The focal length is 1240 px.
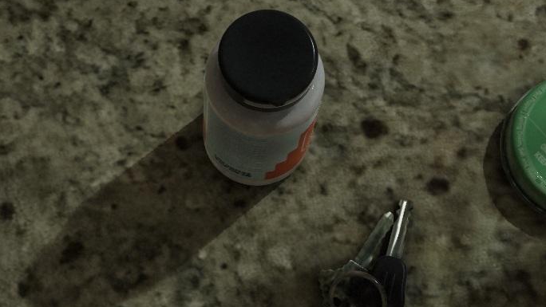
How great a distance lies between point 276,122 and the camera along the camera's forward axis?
1.657ft

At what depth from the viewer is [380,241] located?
22.77 inches

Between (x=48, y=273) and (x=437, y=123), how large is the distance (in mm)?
199

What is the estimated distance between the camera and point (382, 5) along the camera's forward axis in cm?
61.7

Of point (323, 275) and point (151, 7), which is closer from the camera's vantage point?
point (323, 275)

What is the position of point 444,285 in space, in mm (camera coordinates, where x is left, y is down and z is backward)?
(-80, 61, -576)

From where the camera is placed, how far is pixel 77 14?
1.988ft

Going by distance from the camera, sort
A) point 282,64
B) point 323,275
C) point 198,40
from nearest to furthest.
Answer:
point 282,64
point 323,275
point 198,40

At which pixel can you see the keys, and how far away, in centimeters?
[384,286], 56.2 centimeters

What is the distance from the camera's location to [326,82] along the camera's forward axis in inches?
23.74

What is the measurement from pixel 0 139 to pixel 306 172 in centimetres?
14.6

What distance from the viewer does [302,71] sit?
490 mm

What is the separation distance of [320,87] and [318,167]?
8.5 cm

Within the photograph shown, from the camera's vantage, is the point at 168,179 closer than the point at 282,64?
No

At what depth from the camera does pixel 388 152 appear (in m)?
0.594

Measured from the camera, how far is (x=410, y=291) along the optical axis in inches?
22.61

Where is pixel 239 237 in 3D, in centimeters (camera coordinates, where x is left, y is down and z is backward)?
(1.5, 3.9, -57.7)
